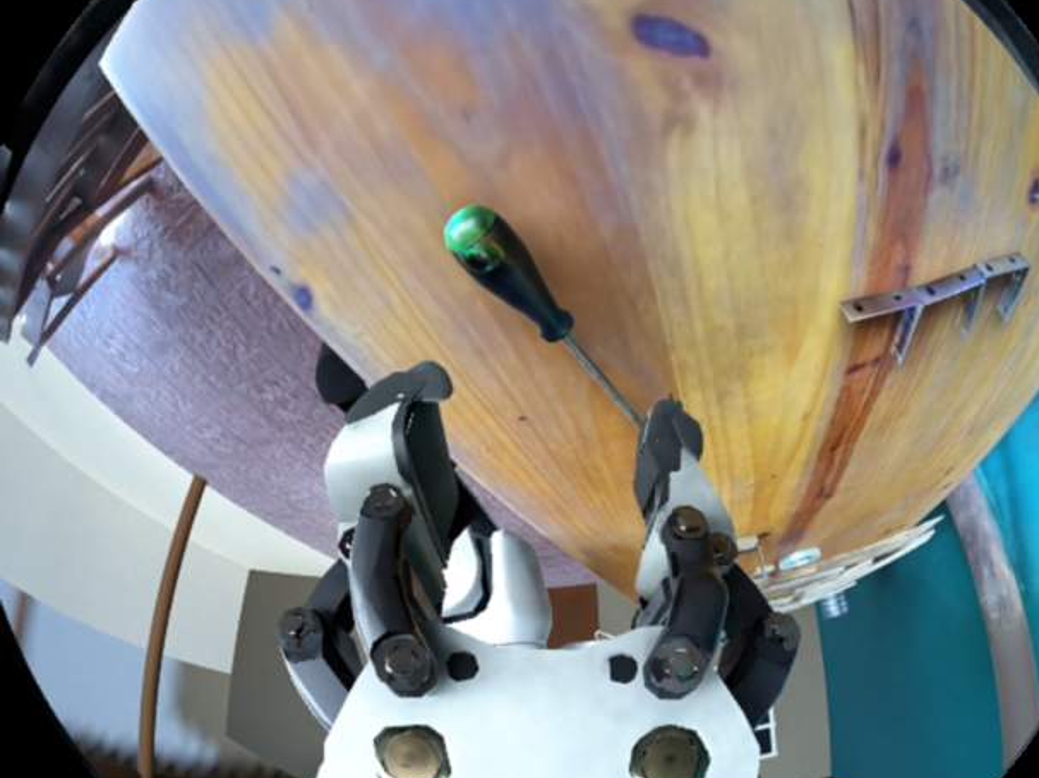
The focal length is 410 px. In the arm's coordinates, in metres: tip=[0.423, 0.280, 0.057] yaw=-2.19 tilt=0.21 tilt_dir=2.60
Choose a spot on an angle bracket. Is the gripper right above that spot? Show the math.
Angle bracket: at (883, 300)
Going straight down, the gripper lands at: (545, 261)
Offset right in the image: about 0.199 m
Offset up in the image: about -0.002 m
Image right, in the arm's axes = (cos(yaw), sin(yaw)) = (cos(-2.19), sin(-2.19)) = (-0.580, -0.814)
Image up, in the arm's axes = (-sin(yaw), cos(yaw)) = (0.814, -0.580)
Move = offset right * image right + offset up * image up = 0.199 * (-0.580, -0.814) + (-0.002) * (0.814, -0.580) = (-0.117, -0.161) m
Target = tip + move = (0.423, 0.280) + (-0.117, -0.161) = (0.306, 0.119) m
Length of the move = sqrt((-0.117)^2 + (-0.161)^2) = 0.199 m
Lined up (within 0.02 m)? 0.199 >= 0.02, so no
